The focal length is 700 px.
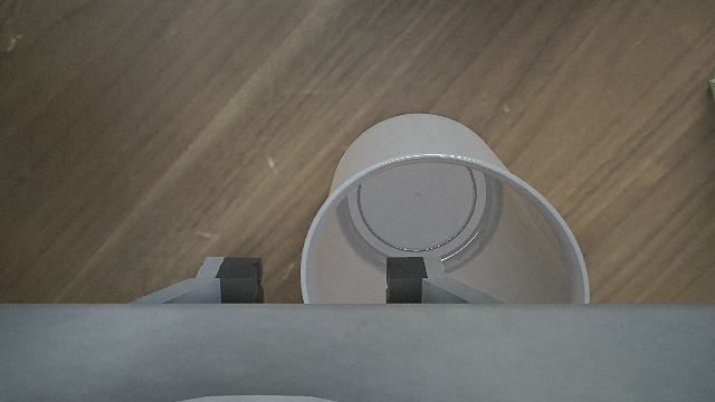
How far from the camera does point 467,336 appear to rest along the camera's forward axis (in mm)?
126

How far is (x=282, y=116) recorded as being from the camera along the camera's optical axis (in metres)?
0.271

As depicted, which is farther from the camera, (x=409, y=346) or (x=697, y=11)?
(x=697, y=11)

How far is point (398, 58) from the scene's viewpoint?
0.265 m

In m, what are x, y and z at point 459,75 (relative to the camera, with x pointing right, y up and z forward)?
(0.039, 0.048, 0.267)

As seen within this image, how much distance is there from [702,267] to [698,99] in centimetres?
7.0

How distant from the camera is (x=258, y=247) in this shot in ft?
0.942

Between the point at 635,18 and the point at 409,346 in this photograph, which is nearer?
the point at 409,346

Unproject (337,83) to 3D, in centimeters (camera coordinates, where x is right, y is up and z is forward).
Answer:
(-0.7, 4.5, 26.7)

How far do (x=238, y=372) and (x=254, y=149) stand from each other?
0.553ft

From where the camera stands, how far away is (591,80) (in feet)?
0.878

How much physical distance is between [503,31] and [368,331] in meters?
0.168

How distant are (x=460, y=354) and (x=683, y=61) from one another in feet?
0.644

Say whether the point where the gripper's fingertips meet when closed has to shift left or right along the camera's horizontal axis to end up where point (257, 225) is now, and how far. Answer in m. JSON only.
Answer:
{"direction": "left", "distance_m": 0.031}

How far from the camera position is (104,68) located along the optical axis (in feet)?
0.870

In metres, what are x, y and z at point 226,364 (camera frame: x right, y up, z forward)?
(-0.022, -0.027, 0.117)

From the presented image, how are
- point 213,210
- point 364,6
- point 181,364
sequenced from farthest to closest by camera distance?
point 213,210
point 364,6
point 181,364

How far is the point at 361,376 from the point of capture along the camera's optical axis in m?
0.113

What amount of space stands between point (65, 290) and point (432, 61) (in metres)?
0.177

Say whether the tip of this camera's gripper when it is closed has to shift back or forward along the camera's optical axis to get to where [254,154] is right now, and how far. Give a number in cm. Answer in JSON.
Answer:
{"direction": "forward", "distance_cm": 8.2}

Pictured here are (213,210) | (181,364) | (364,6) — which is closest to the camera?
(181,364)

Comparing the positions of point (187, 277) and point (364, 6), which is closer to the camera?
point (364, 6)

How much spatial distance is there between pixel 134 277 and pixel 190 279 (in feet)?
0.428

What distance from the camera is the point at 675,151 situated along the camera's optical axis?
27.6 centimetres

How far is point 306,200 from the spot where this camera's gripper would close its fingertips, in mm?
91

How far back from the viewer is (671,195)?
0.281 m

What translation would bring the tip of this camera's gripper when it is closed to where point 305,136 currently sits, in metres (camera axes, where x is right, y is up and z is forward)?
(-0.011, 0.047, 0.080)
